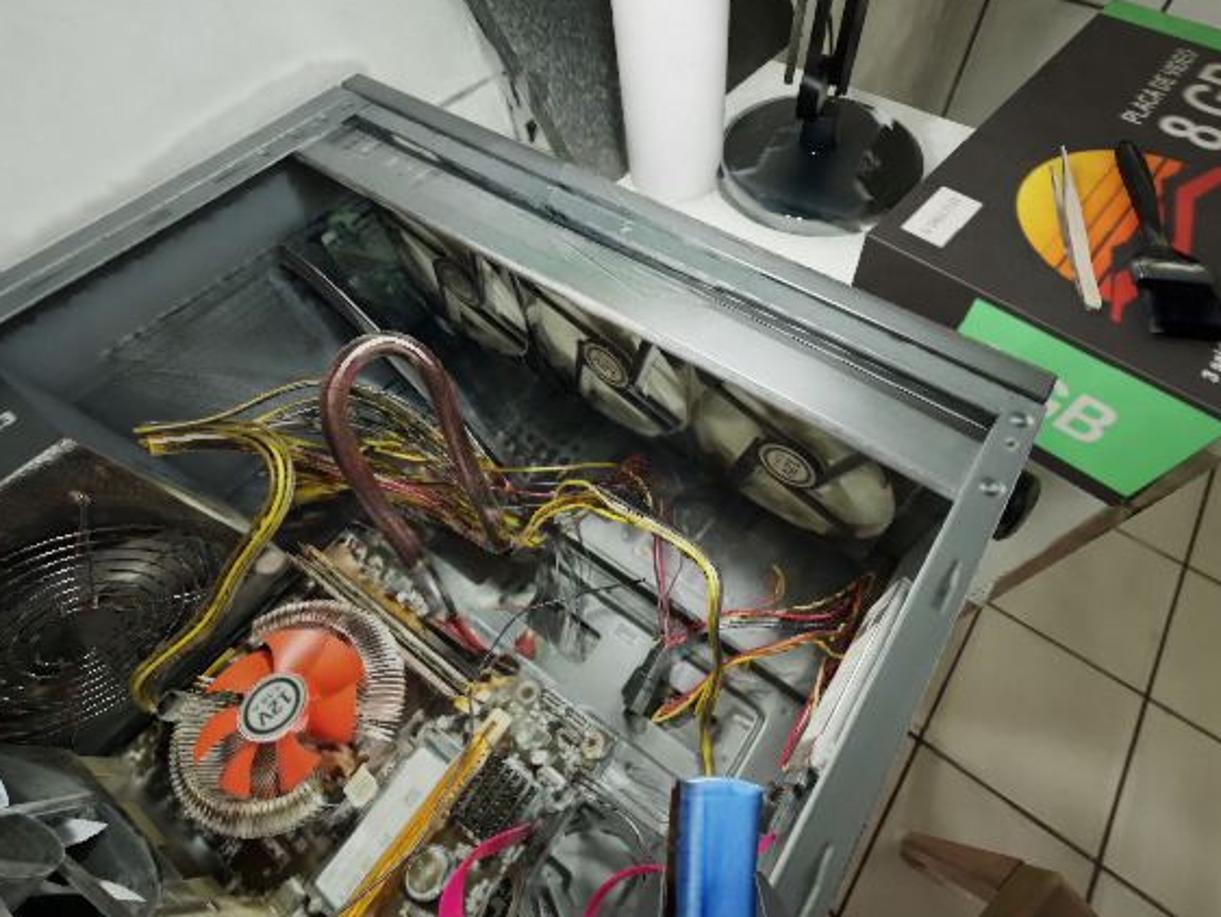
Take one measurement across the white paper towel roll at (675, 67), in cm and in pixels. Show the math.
True size ≈ 6.5 cm
Endpoints: (619, 67), (725, 67)
Apparent size = 725 - 619 = 106 px
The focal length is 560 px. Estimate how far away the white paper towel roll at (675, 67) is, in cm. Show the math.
Depth = focal length × true size / apparent size = 560 × 6.5 / 106 = 34.3 cm
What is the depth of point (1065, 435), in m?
0.276
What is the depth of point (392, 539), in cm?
27.0
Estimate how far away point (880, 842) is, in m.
0.933
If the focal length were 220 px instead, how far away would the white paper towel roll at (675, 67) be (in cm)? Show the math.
Depth = focal length × true size / apparent size = 220 × 6.5 / 106 = 13.5 cm
